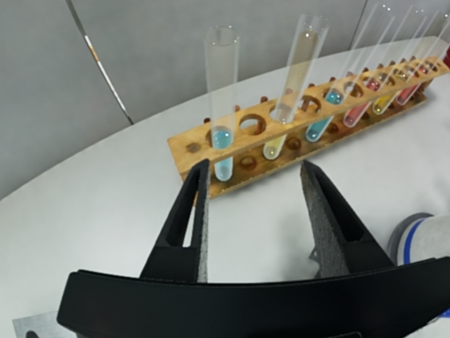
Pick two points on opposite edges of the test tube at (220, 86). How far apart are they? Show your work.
Actual size ≈ 1.6 cm
Edges: (207, 86), (236, 86)
Apparent size = 236 - 207 = 29 px
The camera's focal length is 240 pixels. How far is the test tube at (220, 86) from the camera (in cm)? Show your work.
Depth = focal length * actual size / apparent size = 240 * 1.6 / 29 = 13.2 cm
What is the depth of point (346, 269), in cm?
6.6
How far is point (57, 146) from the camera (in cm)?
25.8
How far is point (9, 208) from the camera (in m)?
0.240
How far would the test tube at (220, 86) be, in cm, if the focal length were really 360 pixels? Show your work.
Depth = focal length * actual size / apparent size = 360 * 1.6 / 29 = 19.9 cm
